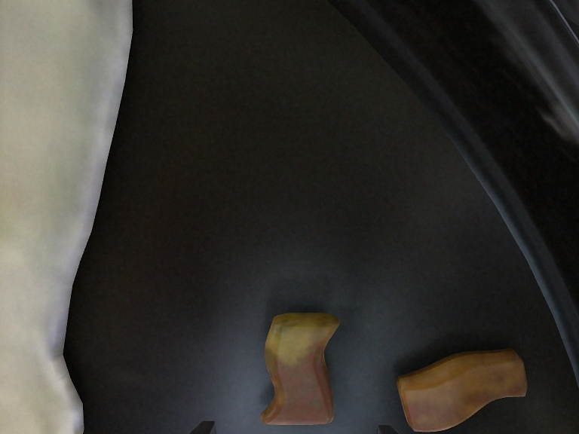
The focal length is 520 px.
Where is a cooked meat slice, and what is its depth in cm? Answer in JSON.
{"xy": [306, 362], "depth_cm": 12.3}
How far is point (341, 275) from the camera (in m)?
0.126
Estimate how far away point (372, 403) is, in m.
0.138
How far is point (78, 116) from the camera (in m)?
0.103
